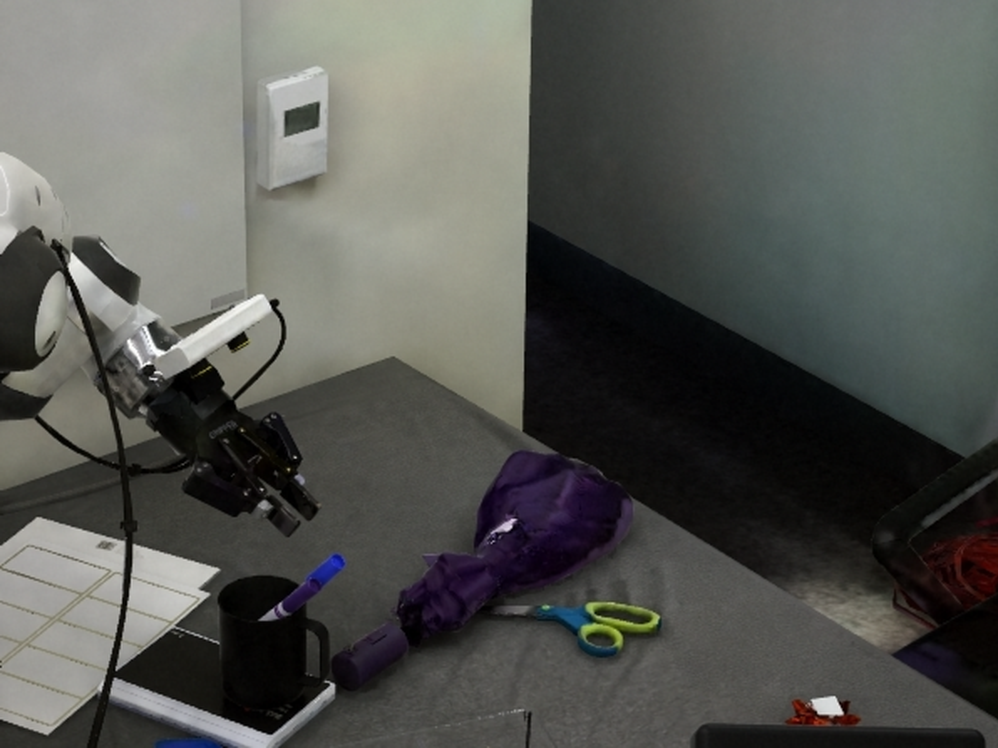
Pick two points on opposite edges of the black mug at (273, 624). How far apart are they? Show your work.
Physical size ≈ 12.5 cm
Endpoints: (271, 575), (277, 709)
Size in pixels = √((277 - 271)² + (709 - 575)²) = 134 px
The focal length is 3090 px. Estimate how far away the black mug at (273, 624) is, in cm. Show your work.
Distance from the camera = focal length · physical size / size in pixels = 3090 · 12.5 / 134 = 288.2 cm
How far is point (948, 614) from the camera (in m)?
3.627
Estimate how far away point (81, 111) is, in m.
3.153
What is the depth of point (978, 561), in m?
4.485
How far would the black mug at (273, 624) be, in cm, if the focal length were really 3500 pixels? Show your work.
Distance from the camera = focal length · physical size / size in pixels = 3500 · 12.5 / 134 = 326.5 cm
